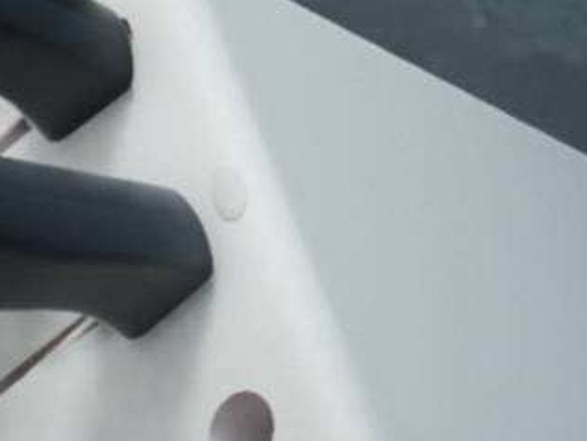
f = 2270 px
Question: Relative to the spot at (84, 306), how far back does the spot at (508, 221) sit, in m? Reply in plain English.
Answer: by 0.055 metres

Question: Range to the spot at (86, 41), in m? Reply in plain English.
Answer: 0.242 metres or so.

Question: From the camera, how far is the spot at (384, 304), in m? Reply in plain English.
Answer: It's roughly 0.237 metres from the lens.

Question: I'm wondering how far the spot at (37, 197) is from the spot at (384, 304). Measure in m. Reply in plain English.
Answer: About 0.042 metres apart.

